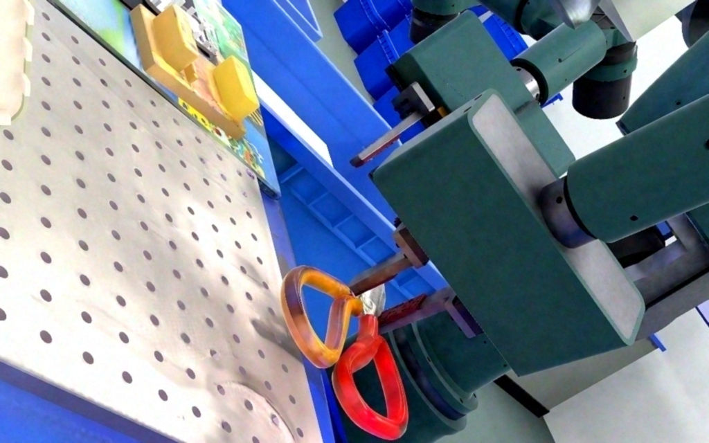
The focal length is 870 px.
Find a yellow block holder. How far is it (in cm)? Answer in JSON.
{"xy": [213, 97], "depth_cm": 69.8}
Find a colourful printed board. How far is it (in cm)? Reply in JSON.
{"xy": [119, 40], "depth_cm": 63.3}
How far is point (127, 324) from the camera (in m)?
0.434
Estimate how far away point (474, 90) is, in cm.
68.5
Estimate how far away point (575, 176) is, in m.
0.439
